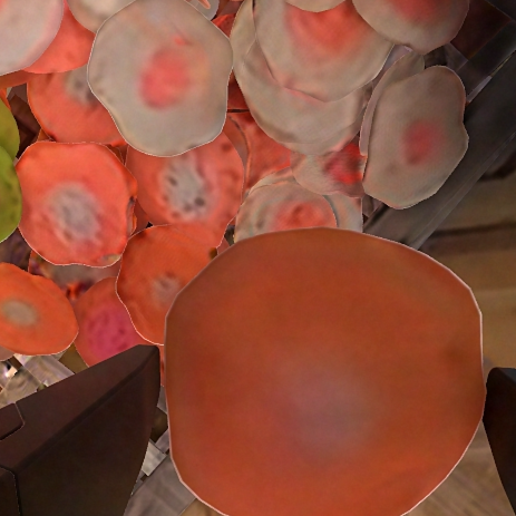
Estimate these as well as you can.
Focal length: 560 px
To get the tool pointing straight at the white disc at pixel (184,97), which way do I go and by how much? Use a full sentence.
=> In the wrist camera view, aligning the jaws with the white disc at pixel (184,97) takes a move of 0.053 meters to the left and 0.046 meters up.
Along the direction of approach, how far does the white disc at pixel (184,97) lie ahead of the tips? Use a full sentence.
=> In the gripper's forward direction, the gap from the tips to the white disc at pixel (184,97) measures 0.189 meters.
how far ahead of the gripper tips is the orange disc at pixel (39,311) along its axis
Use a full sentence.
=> The along-axis distance from the fingertips to the orange disc at pixel (39,311) works out to 0.197 meters.
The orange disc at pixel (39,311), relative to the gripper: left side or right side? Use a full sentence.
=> In the photo, the orange disc at pixel (39,311) is found to the left of the gripper.
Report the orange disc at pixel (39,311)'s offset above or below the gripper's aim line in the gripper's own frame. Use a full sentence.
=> The up/down move of the end effector in its own frame that lines it up with the orange disc at pixel (39,311) is 0.069 meters down.
